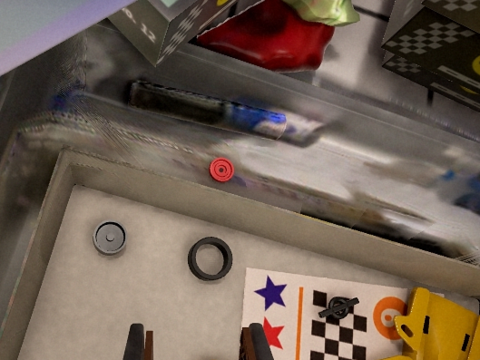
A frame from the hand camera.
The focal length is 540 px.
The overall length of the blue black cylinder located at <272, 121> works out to 0.08 m.
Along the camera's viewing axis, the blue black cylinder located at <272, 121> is 0.27 m out.
